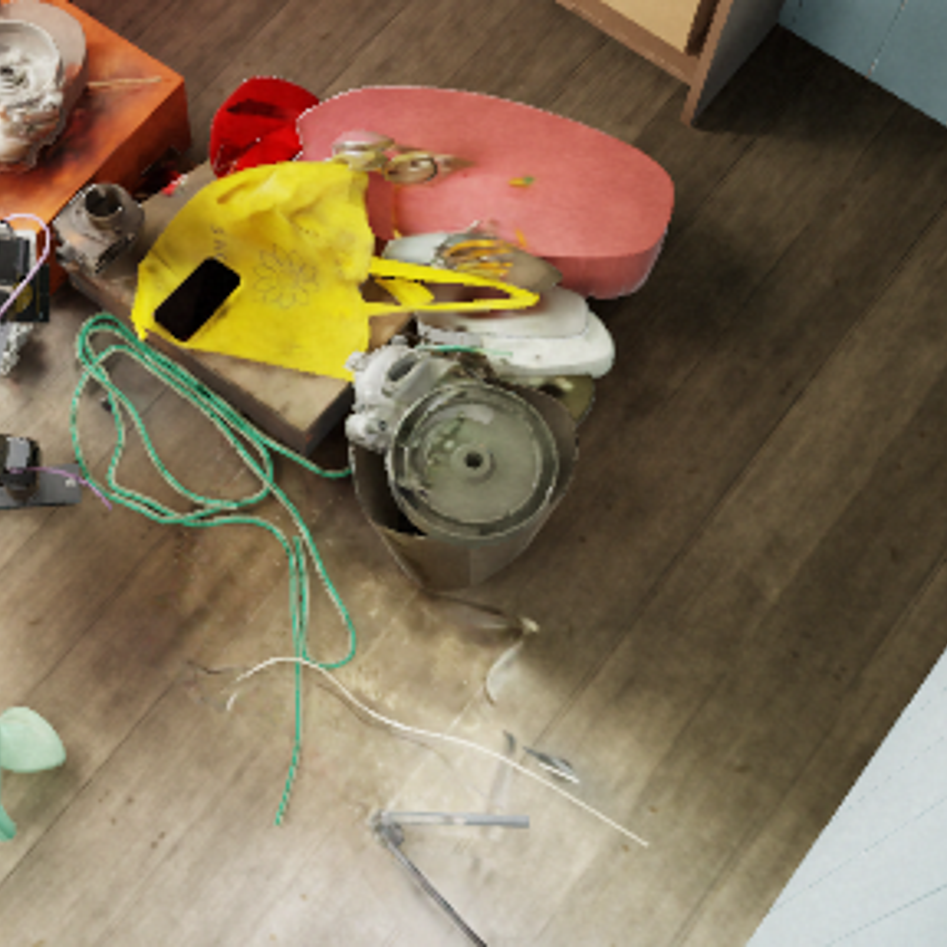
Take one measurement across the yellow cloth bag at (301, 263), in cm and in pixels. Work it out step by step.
Real size: about 65.9 cm
Edges: (161, 235), (512, 306)
Apparent size = sqrt((512 - 161)^2 + (306 - 235)^2) = 358 px
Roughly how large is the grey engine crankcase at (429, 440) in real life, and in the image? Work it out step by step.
Real size: about 38.7 cm
Edges: (355, 399), (545, 506)
Apparent size = sqrt((545 - 355)^2 + (506 - 399)^2) = 218 px
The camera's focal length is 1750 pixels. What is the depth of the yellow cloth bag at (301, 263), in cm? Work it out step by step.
Depth = focal length * real size / apparent size = 1750 * 65.9 / 358 = 322.1 cm
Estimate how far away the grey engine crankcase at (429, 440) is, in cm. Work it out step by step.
Depth = focal length * real size / apparent size = 1750 * 38.7 / 218 = 310.7 cm
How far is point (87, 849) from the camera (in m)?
2.978
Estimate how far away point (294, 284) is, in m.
3.231
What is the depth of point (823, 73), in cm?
360.9
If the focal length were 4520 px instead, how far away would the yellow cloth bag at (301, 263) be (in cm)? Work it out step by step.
Depth = focal length * real size / apparent size = 4520 * 65.9 / 358 = 832.0 cm
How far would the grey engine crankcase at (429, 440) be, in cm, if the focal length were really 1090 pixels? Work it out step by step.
Depth = focal length * real size / apparent size = 1090 * 38.7 / 218 = 193.5 cm
